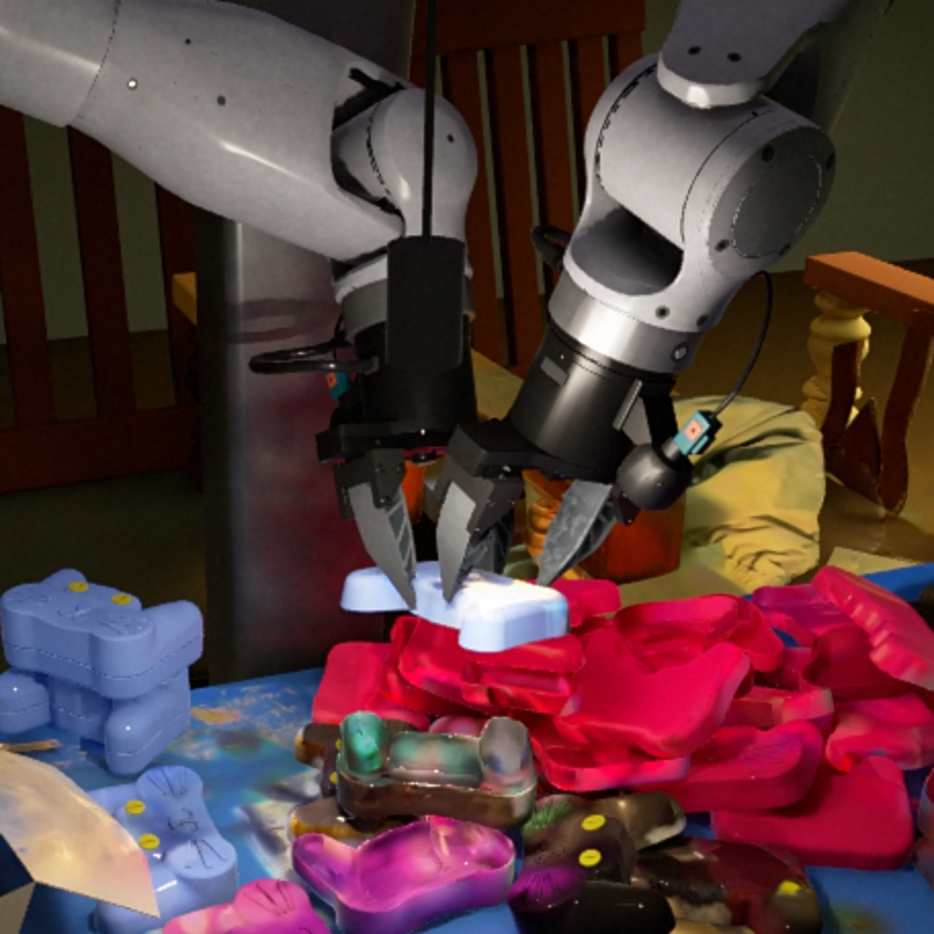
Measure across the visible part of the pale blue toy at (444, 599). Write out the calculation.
Physical span ~ 12.6 cm
Endpoints: (350, 573), (564, 634)
Span in the image = sqrt((564 - 350)**2 + (634 - 573)**2) = 223 px
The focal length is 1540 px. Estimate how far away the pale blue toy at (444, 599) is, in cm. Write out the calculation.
Distance from the camera = focal length * physical span / span in the image = 1540 * 12.6 / 223 = 87.0 cm
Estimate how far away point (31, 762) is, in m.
0.902
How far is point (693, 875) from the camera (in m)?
0.869
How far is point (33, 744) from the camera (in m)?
1.034
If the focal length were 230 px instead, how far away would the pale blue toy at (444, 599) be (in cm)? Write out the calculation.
Distance from the camera = focal length * physical span / span in the image = 230 * 12.6 / 223 = 13.0 cm
